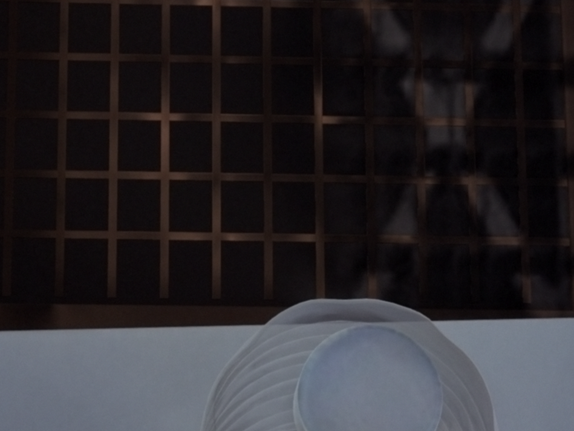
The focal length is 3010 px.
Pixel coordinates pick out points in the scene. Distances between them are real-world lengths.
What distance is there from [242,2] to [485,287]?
0.622 ft

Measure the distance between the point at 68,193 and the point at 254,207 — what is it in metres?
0.091

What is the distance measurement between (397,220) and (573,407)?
0.677 meters

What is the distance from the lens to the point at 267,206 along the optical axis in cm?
147.3

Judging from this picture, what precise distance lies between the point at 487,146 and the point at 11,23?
0.244 metres

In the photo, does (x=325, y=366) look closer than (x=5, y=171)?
Yes

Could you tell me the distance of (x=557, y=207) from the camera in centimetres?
148.5

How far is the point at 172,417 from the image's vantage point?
0.793 meters

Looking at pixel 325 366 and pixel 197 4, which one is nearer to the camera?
pixel 325 366

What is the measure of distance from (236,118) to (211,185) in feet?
0.123

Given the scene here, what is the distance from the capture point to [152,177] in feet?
4.834

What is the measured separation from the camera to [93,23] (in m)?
1.499

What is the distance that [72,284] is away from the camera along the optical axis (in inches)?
57.20

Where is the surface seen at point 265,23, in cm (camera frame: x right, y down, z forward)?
(-1.1, -9.6, 150.5)

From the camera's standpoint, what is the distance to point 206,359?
2.620 ft

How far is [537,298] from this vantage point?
4.818 feet

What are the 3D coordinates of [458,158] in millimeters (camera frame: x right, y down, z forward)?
(85, -28, 1490)

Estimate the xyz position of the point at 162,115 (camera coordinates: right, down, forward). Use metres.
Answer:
(-0.061, -0.049, 1.484)

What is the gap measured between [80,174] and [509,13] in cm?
23.3

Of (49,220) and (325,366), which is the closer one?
(325,366)

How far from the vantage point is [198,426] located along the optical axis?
79.2 centimetres
